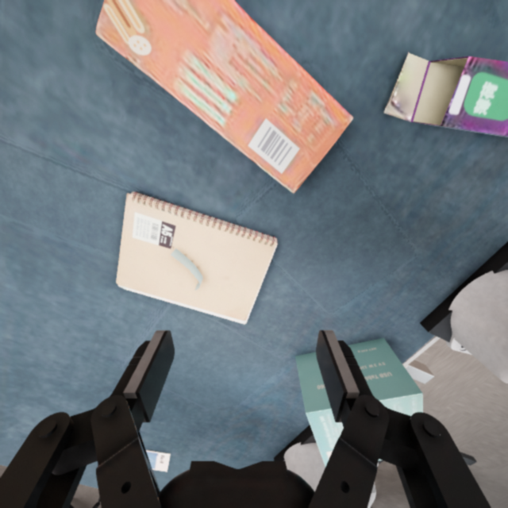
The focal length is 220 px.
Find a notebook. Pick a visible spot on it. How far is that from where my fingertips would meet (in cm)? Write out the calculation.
Where the fingertips would meet: pixel (245, 333), depth: about 13.6 cm
Notebook: pixel (147, 271), depth: about 33.4 cm
Forward = object depth - fingertip depth = 33.4 - 13.6 = 19.8 cm
Right of the fingertips: about -15.5 cm
Down from the fingertips: about -2.3 cm
Straight-line distance = sqrt(forward^2 + right^2 + down^2) = sqrt(19.8^2 + (-15.5)^2 + (-2.3)^2) = 25.3 cm
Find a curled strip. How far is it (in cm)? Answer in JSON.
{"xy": [186, 260], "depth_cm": 31.7}
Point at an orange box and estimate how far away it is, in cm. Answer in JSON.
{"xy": [222, 63], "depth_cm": 19.9}
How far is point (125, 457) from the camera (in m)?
0.069
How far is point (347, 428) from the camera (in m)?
0.080
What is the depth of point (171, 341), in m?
0.130
